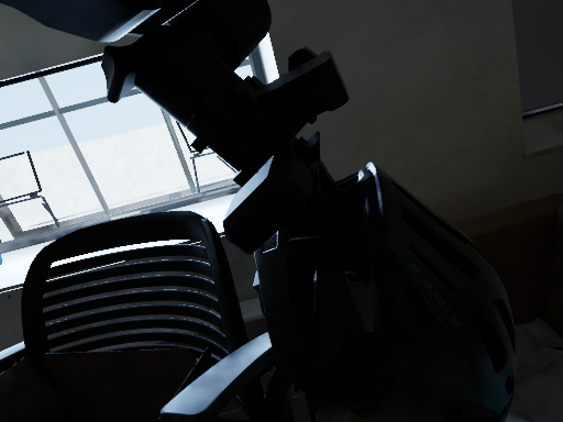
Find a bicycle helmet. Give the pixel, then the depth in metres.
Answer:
(445, 345), 0.249 metres

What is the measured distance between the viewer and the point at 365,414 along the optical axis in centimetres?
28.5

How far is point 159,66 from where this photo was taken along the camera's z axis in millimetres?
244

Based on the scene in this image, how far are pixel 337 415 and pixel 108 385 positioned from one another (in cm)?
41.2

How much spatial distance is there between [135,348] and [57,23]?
1.985 ft

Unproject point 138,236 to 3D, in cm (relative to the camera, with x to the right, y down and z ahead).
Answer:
(-26.3, 4.7, 66.9)

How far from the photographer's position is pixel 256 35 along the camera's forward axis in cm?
30.5

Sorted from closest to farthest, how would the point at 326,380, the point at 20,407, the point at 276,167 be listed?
the point at 276,167 → the point at 326,380 → the point at 20,407

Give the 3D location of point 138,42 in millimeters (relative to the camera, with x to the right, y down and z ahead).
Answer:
(-94, -111, 240)

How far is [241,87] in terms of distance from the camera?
0.259 metres

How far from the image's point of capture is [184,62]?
246 millimetres

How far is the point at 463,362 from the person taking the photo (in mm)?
252

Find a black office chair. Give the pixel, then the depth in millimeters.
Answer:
(205, 395), 350 millimeters

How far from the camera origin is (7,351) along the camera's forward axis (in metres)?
0.681

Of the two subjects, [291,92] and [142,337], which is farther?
[142,337]

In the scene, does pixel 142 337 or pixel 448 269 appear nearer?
pixel 448 269

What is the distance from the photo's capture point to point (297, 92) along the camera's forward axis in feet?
0.810

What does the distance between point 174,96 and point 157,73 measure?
0.69 inches

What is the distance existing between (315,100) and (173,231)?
443 millimetres
